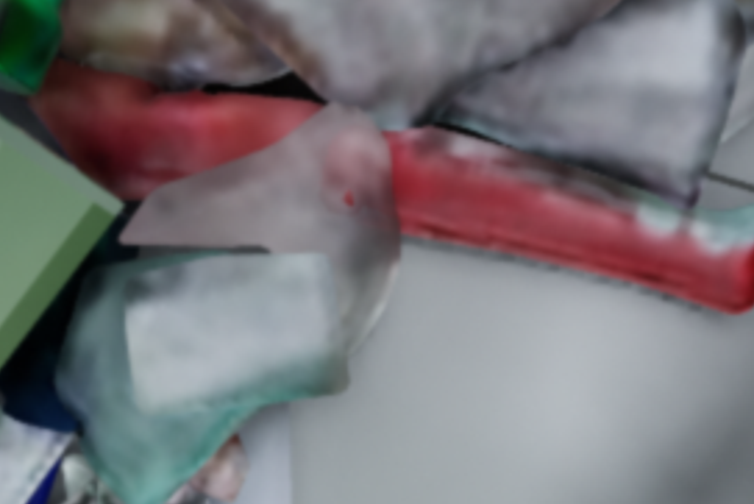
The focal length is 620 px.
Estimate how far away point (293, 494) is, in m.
0.203
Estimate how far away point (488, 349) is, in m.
0.197
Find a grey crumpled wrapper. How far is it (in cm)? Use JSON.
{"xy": [677, 26], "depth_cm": 16.8}
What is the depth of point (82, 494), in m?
0.191
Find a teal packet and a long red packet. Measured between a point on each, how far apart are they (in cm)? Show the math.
Teal packet: at (260, 316), depth ≈ 17.7 cm
Long red packet: at (580, 204), depth ≈ 17.6 cm
Difference across the image ≈ 9.7 cm
Depth difference = 17.7 - 17.6 = 0.1 cm
Distance = √(difference across the image² + depth difference²) = √(9.7² + 0.1²) = 9.7 cm
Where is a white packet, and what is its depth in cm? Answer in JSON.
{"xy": [4, 474], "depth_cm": 19.6}
